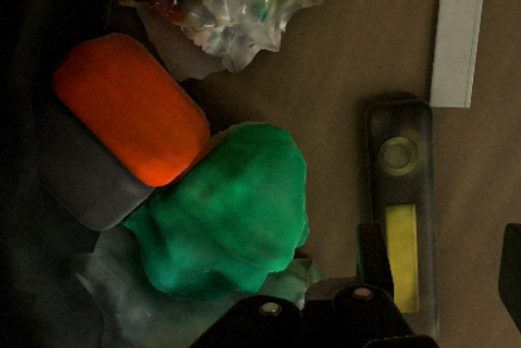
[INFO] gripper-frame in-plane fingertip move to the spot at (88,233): Left 11.8 cm, down 1.9 cm
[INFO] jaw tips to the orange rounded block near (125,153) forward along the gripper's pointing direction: 2.8 cm
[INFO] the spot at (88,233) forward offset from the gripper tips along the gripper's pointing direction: 5.4 cm
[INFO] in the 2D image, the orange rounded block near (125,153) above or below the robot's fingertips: Above
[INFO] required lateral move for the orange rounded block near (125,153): Left
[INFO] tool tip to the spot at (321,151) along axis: 8.2 cm
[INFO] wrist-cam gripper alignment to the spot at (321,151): Left 3.2 cm, up 0.5 cm
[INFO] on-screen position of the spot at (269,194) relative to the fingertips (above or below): Above
